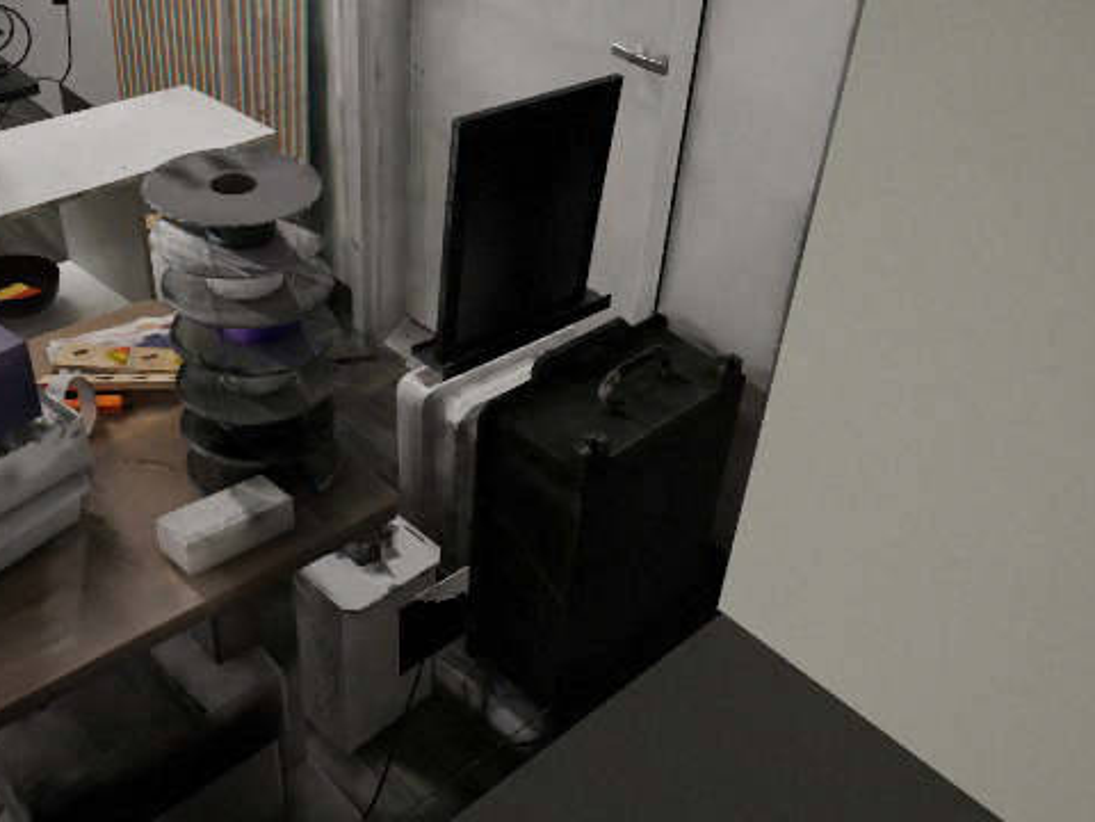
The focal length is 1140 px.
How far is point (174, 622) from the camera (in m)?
1.322
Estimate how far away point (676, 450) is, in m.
2.037
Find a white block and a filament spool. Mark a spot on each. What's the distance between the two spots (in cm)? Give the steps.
White block: pixel (211, 526), depth ≈ 136.8 cm
Filament spool: pixel (256, 215), depth ≈ 126.2 cm
Difference across the image ≈ 36.5 cm
Depth difference = 136.8 − 126.2 = 10.6 cm
Total distance = √(difference across the image² + depth difference²) = √(36.5² + 10.6²) = 38.0 cm
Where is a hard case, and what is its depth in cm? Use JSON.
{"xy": [578, 533], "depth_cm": 190.8}
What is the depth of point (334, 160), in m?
2.896
